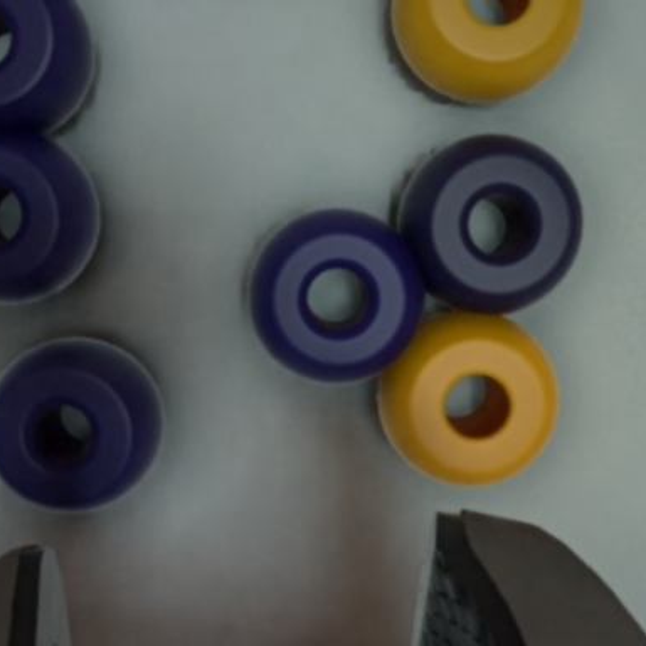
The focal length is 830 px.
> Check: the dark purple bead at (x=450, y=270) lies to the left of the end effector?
nope
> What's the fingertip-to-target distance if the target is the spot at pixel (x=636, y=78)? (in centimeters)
Distance is 11.1cm.
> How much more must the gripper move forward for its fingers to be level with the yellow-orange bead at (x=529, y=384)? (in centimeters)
Roughly 3.9cm ahead of the tips.
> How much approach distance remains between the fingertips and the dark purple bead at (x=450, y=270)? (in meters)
About 0.049m along the axis.
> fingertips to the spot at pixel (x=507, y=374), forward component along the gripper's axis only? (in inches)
Around 1.6in to go.
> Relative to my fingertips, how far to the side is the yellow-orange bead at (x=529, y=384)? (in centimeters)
Estimate: 4.5cm right.
